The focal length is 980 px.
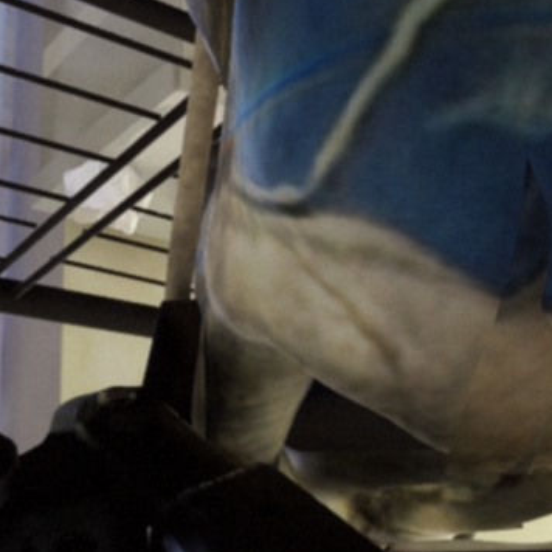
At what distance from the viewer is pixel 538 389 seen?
0.084 metres

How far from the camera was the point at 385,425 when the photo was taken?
7.68 inches

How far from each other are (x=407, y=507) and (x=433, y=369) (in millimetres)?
97

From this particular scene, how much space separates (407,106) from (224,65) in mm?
68

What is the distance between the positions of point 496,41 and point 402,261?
0.020 m

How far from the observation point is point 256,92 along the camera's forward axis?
0.316ft

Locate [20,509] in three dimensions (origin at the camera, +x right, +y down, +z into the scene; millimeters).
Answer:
(-29, 27, 111)

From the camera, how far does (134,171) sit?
1.208m

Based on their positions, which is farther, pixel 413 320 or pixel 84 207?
pixel 84 207

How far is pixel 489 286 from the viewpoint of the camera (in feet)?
0.271

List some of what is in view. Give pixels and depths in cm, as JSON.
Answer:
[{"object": "black metal rack", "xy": [127, 317], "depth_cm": 44.6}]

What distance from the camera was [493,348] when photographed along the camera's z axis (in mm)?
83

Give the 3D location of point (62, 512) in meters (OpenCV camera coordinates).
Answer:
(-0.025, 0.028, 0.113)

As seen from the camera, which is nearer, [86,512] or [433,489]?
[86,512]

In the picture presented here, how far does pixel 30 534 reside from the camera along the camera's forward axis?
0.368ft

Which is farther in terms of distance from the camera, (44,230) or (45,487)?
(44,230)

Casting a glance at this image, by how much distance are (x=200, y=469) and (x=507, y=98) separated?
0.053 m

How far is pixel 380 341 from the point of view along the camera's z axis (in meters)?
0.087
